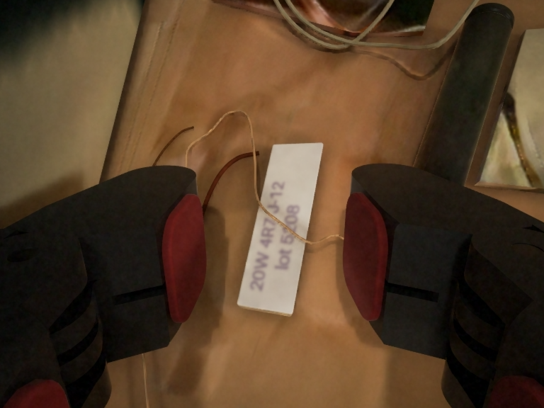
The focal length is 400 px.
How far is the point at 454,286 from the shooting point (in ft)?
0.32

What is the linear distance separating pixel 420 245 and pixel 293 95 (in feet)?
0.43

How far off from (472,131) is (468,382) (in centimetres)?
11.8

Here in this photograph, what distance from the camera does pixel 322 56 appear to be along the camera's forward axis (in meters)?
0.22

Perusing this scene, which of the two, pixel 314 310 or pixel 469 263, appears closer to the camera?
pixel 469 263

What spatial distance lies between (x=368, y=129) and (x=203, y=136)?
0.08 metres

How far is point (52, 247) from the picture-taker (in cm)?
8.5

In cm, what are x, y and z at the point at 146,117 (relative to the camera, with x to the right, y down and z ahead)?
(-6.4, -4.4, 20.4)

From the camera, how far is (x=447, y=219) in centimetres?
9.9

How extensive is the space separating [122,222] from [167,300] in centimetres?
2.5

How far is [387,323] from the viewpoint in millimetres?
110

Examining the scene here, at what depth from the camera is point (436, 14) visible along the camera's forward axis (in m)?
0.23

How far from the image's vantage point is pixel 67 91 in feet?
0.50

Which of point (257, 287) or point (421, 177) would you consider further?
point (257, 287)

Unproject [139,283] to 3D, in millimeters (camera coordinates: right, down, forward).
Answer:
(-34, 20, 102)

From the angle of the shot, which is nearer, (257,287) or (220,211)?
(257,287)

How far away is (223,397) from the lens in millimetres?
162
